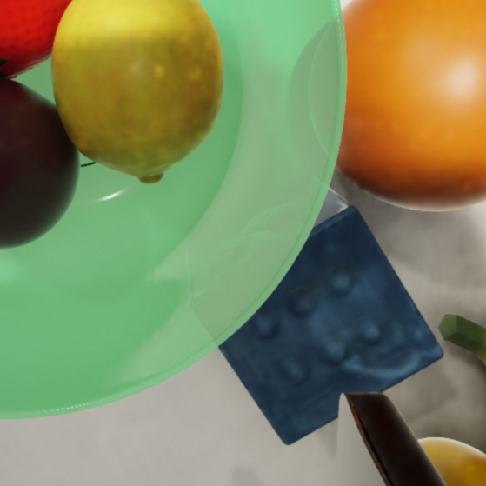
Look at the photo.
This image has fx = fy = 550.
Q: Where along the depth axis is the dark red plum, counting from the camera? Use m. Just the number.
A: 0.147
Q: remaining fingertip advance to the toy lemon seen at (132,94)? Use m. Just the number.
A: 0.061
Q: How far forward is the spot at pixel (449,323), measured from the fingertips along where the gripper points? Use m. Just the number.
A: 0.099
Q: How far is the dark red plum displaced vertically from the end effector's aim, in the end effector frame? Use m. Just the number. Count up as positive.
A: 0.031
